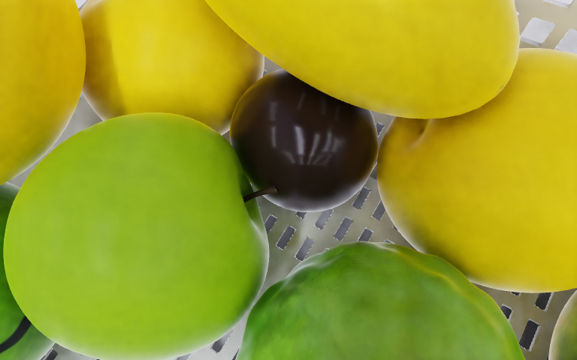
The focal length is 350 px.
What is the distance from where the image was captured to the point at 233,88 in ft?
0.423

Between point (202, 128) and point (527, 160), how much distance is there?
0.083m

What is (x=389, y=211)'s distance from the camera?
4.51 inches

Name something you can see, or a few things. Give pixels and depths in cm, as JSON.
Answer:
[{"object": "green fake apple", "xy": [134, 216], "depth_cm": 8.0}]

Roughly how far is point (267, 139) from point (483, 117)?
5.9 cm

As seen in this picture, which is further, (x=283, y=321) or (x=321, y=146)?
(x=321, y=146)

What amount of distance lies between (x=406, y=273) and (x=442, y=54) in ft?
0.159

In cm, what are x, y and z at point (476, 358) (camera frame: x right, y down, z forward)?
(3.8, 3.6, 7.0)

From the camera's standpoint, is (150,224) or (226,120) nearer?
(150,224)

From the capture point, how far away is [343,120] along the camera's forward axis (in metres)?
0.109

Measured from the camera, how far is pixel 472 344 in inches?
2.84

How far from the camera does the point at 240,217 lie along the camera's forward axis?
97mm

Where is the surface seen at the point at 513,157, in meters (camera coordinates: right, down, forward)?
(0.050, -0.005, 0.078)

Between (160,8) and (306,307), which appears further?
(160,8)

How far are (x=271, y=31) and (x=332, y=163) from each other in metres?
0.044

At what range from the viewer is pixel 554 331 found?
106 millimetres

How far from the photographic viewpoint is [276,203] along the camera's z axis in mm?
128

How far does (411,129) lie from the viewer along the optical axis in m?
0.110
